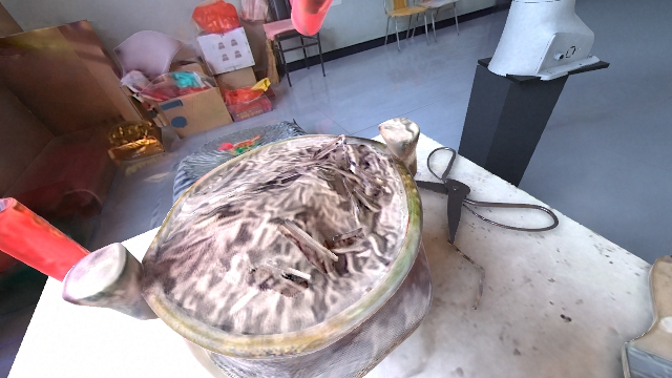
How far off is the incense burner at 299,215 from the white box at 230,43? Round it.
About 7 ft, straight-line.
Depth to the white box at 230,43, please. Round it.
Roughly 6 ft.
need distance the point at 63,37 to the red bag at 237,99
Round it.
Roughly 3 ft.
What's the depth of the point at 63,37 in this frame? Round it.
Its depth is about 5 ft.
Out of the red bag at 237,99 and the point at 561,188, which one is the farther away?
The red bag at 237,99 is further.
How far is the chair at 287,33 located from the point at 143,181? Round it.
They're about 5 ft apart.
